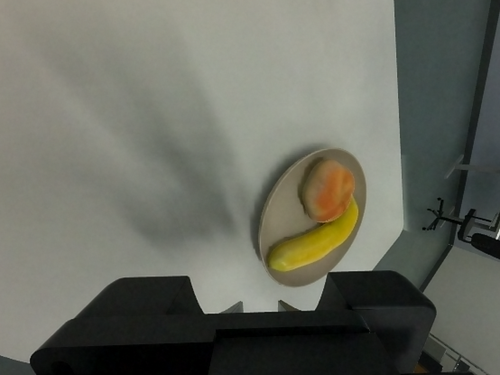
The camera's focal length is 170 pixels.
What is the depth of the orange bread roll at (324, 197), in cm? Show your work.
Physical span ≈ 8.8 cm
Opposite edges: (313, 220), (341, 164)
Span in pixels = √((341 - 313)² + (220 - 164)²) = 63 px
Depth = focal length × physical span / span in pixels = 170 × 8.8 / 63 = 23.7 cm
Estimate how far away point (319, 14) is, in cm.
20.8
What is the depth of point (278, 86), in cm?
20.6
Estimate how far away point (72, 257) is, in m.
0.15
